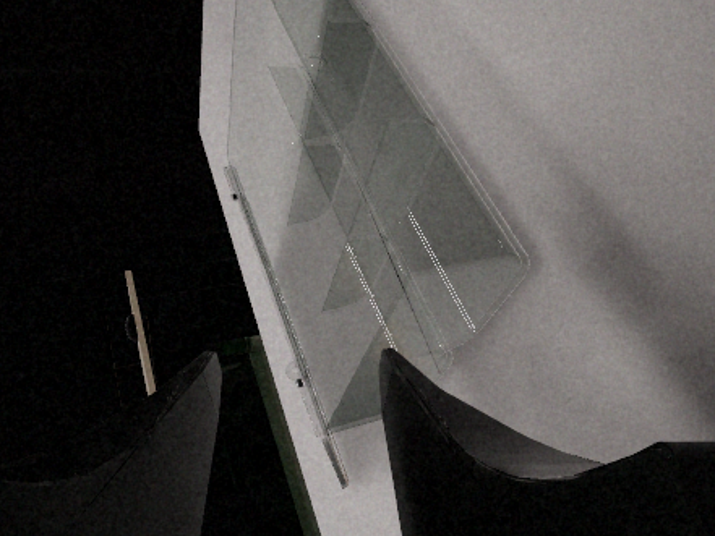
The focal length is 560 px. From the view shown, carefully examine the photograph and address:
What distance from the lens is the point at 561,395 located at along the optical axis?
0.171m

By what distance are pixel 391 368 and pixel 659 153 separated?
77mm

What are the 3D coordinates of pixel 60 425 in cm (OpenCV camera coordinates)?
(-77.0, 40.8, 134.5)

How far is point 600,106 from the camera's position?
147 mm

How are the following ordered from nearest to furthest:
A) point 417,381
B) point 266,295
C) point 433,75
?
point 417,381 → point 433,75 → point 266,295

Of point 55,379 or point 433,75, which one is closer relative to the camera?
point 433,75

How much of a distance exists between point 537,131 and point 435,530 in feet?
0.380

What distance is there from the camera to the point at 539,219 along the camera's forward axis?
0.559ft

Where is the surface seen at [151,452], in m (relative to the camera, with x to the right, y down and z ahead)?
(-0.035, 0.031, 0.089)

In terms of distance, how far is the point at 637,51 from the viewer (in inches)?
5.36

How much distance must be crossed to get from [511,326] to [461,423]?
100mm

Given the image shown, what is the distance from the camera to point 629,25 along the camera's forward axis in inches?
5.40

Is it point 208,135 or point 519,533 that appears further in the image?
point 208,135

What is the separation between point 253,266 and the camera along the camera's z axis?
0.500 metres

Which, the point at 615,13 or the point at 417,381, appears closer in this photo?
the point at 417,381

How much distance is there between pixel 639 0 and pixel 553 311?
0.080m

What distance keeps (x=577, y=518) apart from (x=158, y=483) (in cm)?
7.2

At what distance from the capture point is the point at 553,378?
174mm

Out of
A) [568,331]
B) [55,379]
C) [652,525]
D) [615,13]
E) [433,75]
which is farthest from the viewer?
[55,379]

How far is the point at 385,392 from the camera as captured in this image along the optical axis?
0.142 m

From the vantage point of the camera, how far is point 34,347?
142.4 cm

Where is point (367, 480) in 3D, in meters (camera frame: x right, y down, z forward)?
(0.005, 0.128, 0.326)

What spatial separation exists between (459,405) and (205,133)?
564 millimetres
